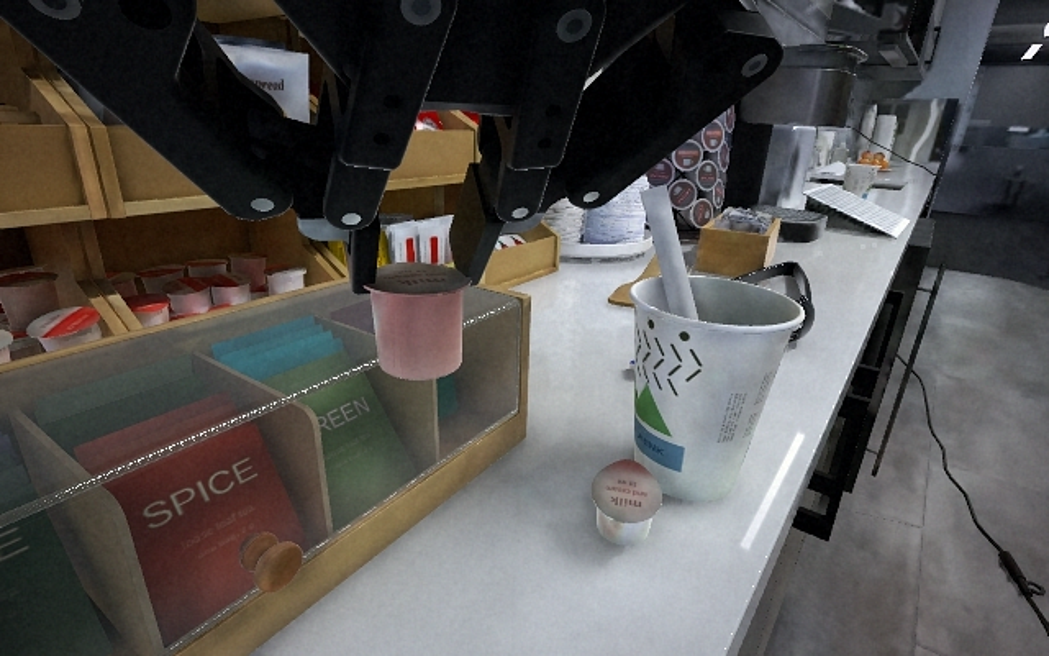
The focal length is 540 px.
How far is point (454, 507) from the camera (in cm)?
28.8
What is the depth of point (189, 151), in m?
0.097
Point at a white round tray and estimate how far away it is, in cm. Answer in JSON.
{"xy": [617, 251], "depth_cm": 79.3}
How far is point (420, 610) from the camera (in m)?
0.228
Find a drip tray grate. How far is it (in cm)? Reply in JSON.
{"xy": [866, 212], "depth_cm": 119.1}
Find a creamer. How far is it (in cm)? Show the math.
Location: (415, 315)
Edges: (373, 316), (462, 326)
Apparent span = √((462 − 373)² + (326 − 316)²) = 90 px
Physical span ≈ 2.7 cm
Distance = focal length × physical span / apparent span = 540 × 2.7 / 90 = 16.2 cm
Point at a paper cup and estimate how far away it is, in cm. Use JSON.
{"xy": [694, 384], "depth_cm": 26.8}
